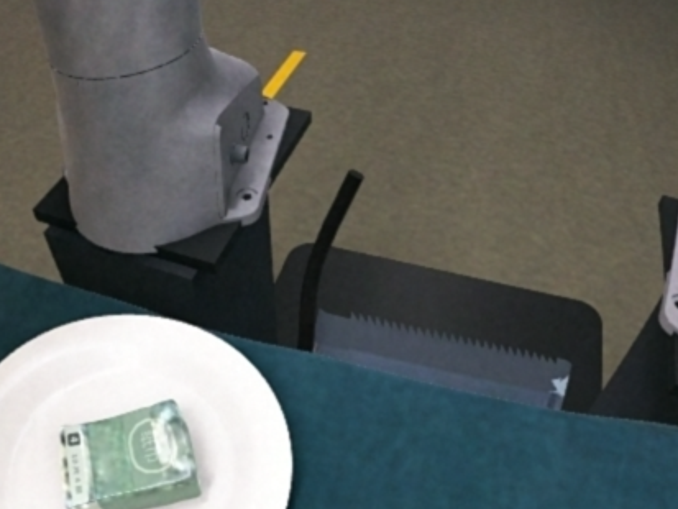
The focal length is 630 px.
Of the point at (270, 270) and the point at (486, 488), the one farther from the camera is the point at (270, 270).
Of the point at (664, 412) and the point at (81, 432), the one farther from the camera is the point at (664, 412).
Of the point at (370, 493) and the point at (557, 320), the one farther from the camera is the point at (557, 320).
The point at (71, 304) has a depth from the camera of 42 centimetres.
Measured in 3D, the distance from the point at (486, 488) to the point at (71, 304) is 30 centimetres.
